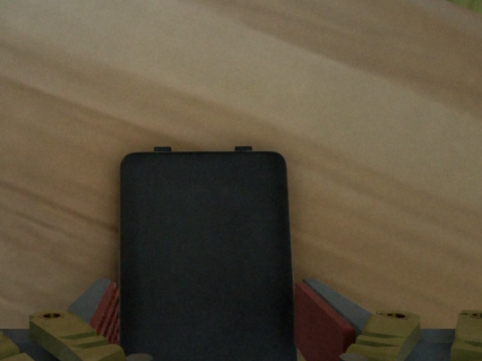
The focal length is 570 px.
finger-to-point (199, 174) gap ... 5 cm
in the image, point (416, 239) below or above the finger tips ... above
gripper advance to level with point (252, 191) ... 2 cm
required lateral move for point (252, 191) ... right
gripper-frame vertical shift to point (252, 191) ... up 4 cm
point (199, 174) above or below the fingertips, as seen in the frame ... above
